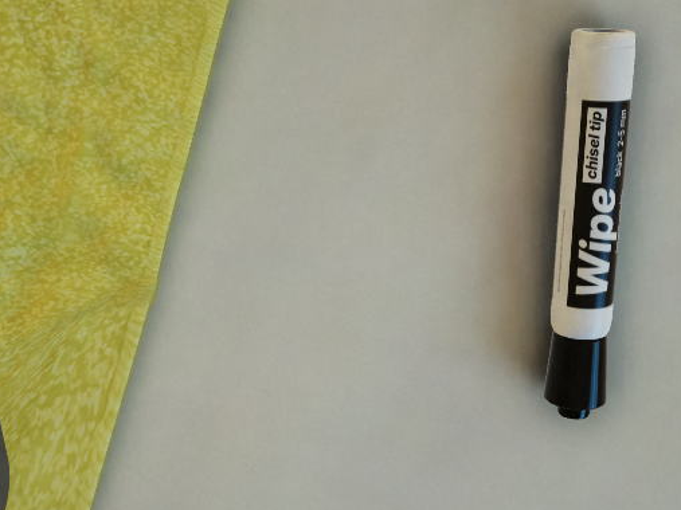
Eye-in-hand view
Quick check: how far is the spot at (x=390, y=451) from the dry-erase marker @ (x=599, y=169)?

~11.8 cm

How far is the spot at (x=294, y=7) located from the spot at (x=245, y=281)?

~8.7 cm

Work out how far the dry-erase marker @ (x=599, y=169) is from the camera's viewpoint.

~33.2 cm

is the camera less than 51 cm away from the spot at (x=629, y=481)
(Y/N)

Y

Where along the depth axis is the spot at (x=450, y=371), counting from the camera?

~37.0 cm

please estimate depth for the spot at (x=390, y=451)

~37.8 cm

